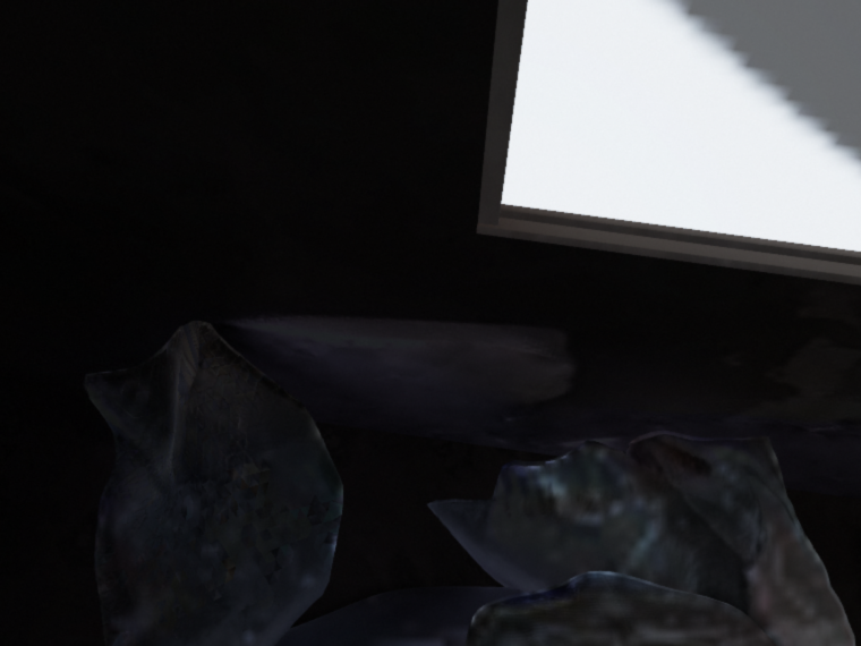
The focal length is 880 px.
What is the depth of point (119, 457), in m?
0.52
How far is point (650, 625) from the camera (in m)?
0.52
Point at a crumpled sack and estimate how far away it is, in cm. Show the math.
Location: (182, 554)
Edge pixels: (102, 494), (340, 479)
Apparent size = √((340 − 102)² + (494 − 479)²) = 238 px
True size ≈ 15.1 cm
Distance from the camera = focal length × true size / apparent size = 880 × 15.1 / 238 = 55.8 cm
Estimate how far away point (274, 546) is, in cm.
57.7
